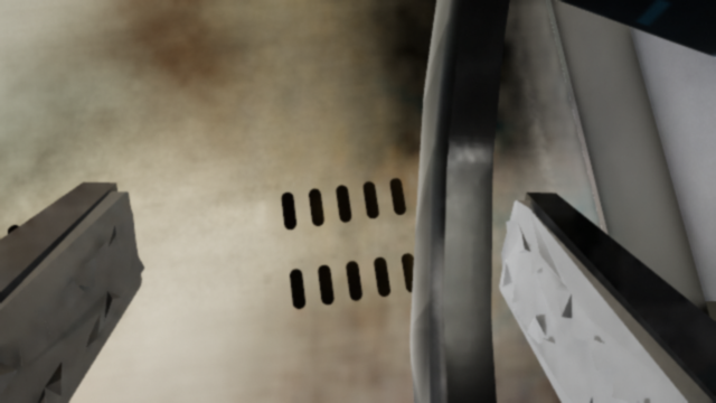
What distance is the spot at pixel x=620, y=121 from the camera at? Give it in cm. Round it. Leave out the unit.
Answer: 34
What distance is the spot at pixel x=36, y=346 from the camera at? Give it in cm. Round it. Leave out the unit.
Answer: 5
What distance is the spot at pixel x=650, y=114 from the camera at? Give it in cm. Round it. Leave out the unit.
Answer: 35
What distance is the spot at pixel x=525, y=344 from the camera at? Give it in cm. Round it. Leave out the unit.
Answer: 31
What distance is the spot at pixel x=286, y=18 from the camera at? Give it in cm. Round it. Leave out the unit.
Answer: 35
